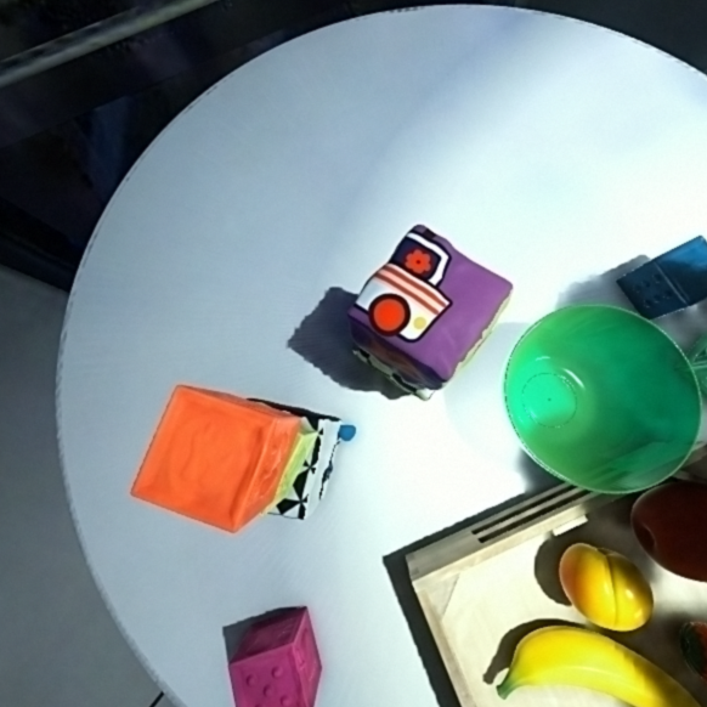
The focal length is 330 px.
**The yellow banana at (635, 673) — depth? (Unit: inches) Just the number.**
9.8

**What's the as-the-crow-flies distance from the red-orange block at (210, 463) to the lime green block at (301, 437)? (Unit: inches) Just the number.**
2.4

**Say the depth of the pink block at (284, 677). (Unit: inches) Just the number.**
10.1

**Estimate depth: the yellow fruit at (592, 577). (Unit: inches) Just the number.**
9.9

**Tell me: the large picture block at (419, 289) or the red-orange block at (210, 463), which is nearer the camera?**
red-orange block

